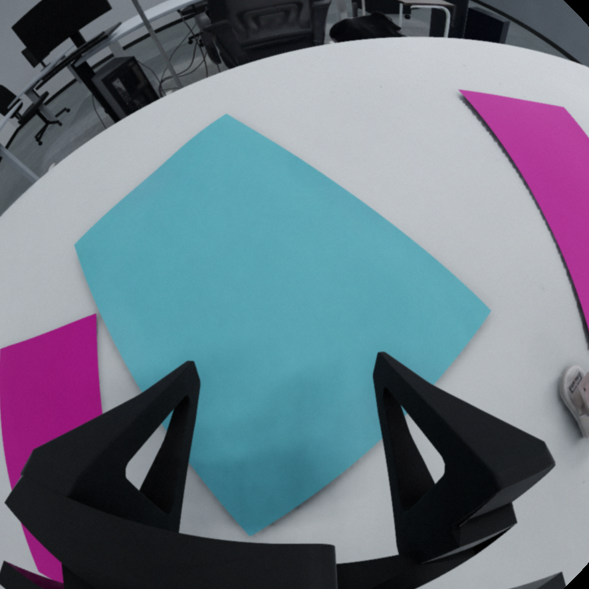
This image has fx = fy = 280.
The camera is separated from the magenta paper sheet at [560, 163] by 0.188 meters.
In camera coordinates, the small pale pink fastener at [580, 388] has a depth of 0.113 meters.
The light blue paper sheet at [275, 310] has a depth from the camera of 0.182 meters.
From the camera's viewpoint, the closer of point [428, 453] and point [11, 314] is point [428, 453].
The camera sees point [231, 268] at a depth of 0.196 meters.
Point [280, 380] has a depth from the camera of 0.167 meters.
